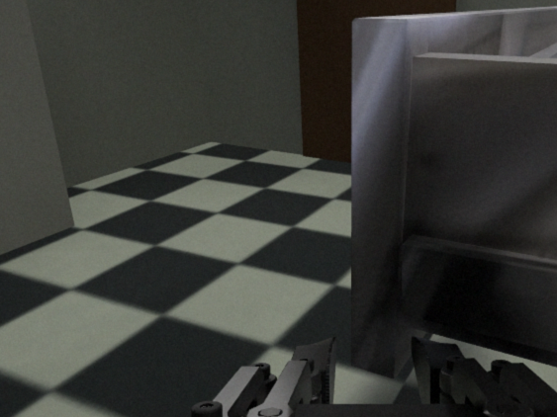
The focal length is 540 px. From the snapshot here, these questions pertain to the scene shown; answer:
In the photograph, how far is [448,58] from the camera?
0.539 feet

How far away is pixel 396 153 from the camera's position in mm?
180

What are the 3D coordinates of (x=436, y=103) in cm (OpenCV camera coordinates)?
(5.1, -3.4, 17.1)

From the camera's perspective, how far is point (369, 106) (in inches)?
7.09

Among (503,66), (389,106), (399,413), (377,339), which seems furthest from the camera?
(377,339)

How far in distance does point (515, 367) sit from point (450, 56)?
3.82 inches

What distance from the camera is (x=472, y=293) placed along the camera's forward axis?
170mm

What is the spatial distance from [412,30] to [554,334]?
0.105 m

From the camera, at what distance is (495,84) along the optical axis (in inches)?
6.23

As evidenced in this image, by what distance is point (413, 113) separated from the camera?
0.578 ft

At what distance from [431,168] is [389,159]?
1.5 cm

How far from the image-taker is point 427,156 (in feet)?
0.582

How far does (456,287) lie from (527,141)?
5.2 cm

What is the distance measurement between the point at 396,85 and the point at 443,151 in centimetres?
2.7

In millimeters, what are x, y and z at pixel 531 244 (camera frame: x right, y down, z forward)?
(82, 12, 165)

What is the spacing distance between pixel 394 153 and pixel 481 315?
0.061 meters

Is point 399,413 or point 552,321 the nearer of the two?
point 399,413

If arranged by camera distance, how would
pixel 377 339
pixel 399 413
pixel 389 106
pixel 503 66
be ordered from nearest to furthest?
pixel 399 413 → pixel 503 66 → pixel 389 106 → pixel 377 339

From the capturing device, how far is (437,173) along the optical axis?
0.177 meters

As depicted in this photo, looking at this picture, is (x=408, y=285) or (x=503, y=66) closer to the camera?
(x=503, y=66)

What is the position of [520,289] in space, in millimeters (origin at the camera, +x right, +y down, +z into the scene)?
(76, 25, 161)

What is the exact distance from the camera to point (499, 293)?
165 mm

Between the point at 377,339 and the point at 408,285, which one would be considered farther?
the point at 377,339
